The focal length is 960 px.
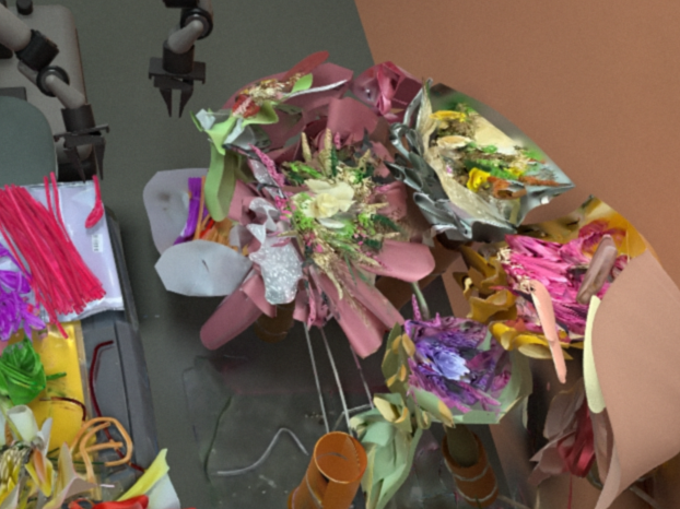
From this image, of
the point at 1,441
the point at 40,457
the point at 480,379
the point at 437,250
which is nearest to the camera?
the point at 40,457

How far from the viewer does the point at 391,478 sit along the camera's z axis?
1879 millimetres

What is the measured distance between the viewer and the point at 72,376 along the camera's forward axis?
1723 mm

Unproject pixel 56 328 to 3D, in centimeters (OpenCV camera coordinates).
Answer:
(-51.6, 13.5, 176.0)

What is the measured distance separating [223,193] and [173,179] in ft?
0.57

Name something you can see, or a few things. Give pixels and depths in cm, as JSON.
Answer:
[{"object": "mauve wrapped bouquet", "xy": [344, 202], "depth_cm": 190.4}, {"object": "orange tube vase", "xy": [327, 488], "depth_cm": 189.5}, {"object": "grey wrapped bouquet", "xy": [470, 196], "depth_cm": 166.3}, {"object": "white plastic packaging", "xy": [77, 203], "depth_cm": 188.6}, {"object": "green wrapped bouquet", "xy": [494, 386], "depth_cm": 174.7}]

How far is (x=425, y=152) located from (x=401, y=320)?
1.164ft

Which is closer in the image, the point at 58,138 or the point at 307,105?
the point at 58,138

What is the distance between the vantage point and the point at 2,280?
1773 millimetres

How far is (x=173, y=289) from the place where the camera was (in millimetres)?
2128

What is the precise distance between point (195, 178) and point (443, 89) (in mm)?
734

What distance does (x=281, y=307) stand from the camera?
85.61 inches

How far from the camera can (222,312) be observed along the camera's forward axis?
2.14 metres

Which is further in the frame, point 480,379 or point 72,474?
point 480,379

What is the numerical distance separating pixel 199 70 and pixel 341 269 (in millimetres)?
461

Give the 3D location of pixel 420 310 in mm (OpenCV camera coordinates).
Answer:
(158, 110, 1876)

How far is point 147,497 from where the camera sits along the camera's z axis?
1.60 metres

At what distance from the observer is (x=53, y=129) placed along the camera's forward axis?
2.33m
